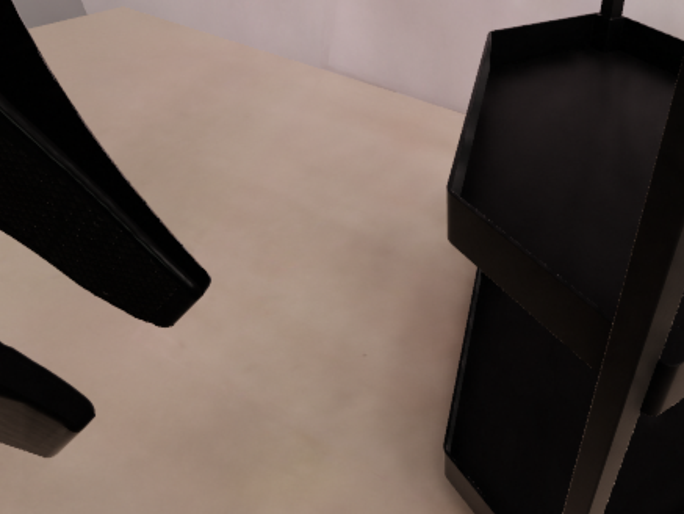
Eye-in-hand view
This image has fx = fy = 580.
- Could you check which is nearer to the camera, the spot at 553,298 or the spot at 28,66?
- Between the spot at 553,298 and the spot at 28,66, the one more in the foreground is the spot at 28,66.
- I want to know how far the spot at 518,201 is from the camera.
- The spot at 518,201 appears at a camera distance of 222 millimeters.
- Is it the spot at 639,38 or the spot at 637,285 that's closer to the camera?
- Weighing the spot at 639,38 against the spot at 637,285 for camera distance, the nearer is the spot at 637,285.
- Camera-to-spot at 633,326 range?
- From the viewpoint of this photo, the spot at 633,326 is 118 millimeters away.
